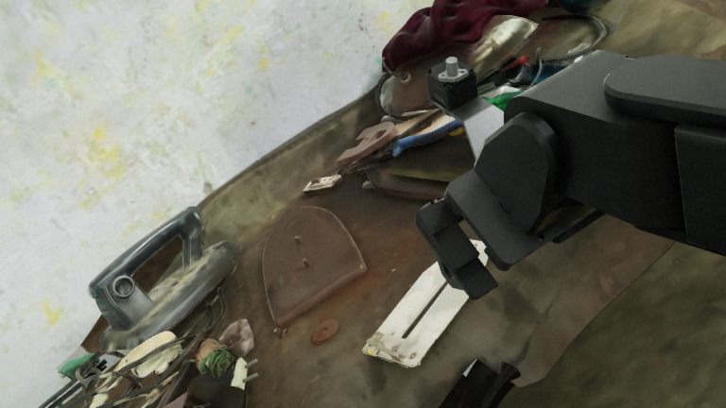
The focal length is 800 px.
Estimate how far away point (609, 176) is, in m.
0.392
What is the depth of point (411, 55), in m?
1.111
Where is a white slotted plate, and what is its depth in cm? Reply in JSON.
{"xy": [411, 351], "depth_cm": 76.2}
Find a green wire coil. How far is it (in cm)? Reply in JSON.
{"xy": [217, 357], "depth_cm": 86.9}
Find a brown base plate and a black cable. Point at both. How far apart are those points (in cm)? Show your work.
Brown base plate: at (310, 252), depth ≈ 99.5 cm
Black cable: at (168, 370), depth ≈ 89.2 cm
Offset across the image ≈ 19.6 cm
Depth offset = 99.5 - 89.2 = 10.3 cm
Distance = √(offset across the image² + depth offset²) = √(19.6² + 10.3²) = 22.1 cm
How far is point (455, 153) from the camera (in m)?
0.976
